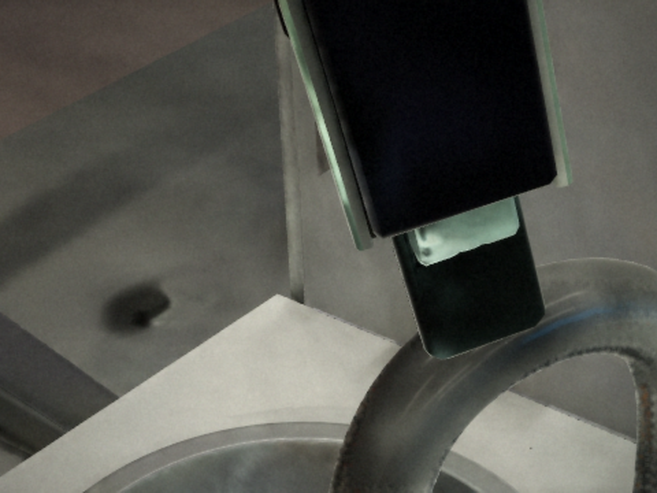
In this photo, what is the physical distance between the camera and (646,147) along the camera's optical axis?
483 millimetres

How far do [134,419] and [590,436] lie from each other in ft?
0.505

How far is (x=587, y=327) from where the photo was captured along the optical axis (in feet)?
1.023

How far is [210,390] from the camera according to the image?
0.569m

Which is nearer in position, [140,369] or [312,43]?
[312,43]

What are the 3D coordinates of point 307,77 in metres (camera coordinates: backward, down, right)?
(-0.211, -0.022, -0.003)

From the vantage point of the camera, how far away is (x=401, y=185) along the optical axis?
224mm

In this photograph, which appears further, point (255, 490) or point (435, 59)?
point (255, 490)

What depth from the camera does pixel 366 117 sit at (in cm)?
21.5

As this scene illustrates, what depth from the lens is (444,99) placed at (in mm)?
216

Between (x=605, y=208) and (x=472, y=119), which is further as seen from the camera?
(x=605, y=208)

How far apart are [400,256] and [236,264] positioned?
3.976 ft

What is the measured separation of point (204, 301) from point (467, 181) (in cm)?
120.4

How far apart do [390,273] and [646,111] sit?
13.2 centimetres

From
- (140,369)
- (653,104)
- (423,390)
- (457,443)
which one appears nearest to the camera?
(423,390)

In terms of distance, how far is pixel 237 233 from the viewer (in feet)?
4.995

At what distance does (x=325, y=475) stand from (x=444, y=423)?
24.8cm

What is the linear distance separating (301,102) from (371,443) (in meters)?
0.280

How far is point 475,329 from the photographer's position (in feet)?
0.906

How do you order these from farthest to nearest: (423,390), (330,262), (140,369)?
(140,369) → (330,262) → (423,390)

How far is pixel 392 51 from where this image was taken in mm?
208

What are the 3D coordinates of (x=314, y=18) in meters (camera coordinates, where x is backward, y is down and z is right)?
(-0.203, -0.028, -0.002)

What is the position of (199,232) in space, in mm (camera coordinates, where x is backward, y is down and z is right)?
(-1528, -13, -121)
